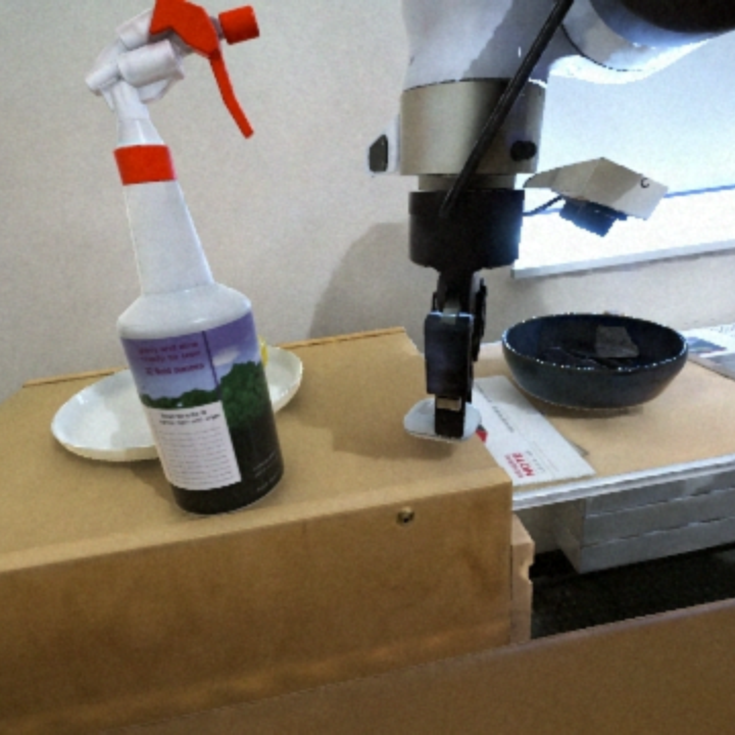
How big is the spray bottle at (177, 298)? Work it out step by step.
Physical span: about 22.4 cm
Endpoints: (139, 184), (246, 507)
Span in pixels = sqrt((246 - 139)^2 + (507 - 184)^2) = 340 px
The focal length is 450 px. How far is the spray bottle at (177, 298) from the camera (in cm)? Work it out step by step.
Depth = focal length * physical span / span in pixels = 450 * 22.4 / 340 = 29.6 cm
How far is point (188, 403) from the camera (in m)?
0.291
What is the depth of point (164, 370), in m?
0.282
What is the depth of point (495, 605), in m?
0.372
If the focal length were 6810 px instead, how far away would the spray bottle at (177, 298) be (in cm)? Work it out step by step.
Depth = focal length * physical span / span in pixels = 6810 * 22.4 / 340 = 448.7 cm
